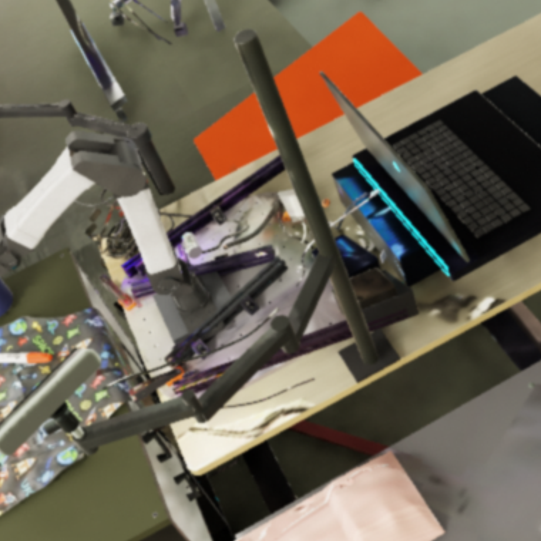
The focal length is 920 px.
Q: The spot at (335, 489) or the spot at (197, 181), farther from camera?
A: The spot at (197, 181)
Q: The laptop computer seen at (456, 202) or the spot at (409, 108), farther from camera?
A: The spot at (409, 108)
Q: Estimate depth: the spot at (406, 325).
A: About 169 cm
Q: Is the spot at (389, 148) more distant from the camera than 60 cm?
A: Yes
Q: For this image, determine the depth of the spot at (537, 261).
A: About 170 cm
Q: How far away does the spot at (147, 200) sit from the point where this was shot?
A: About 161 cm
